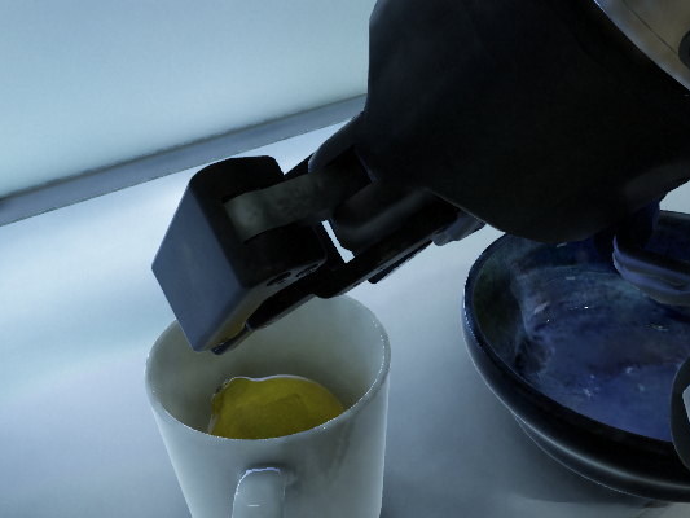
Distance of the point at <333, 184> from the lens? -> That's 0.163 meters.
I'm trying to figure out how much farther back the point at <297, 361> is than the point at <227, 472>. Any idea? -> Approximately 0.083 meters.
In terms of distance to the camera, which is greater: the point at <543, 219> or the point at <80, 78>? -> The more distant is the point at <80, 78>.
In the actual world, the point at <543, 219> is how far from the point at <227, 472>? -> ~0.151 meters
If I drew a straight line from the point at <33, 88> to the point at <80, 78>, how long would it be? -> 0.030 meters
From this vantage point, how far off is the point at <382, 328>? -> The point at <382, 328> sits about 0.283 meters away.
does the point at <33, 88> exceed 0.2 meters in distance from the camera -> Yep.
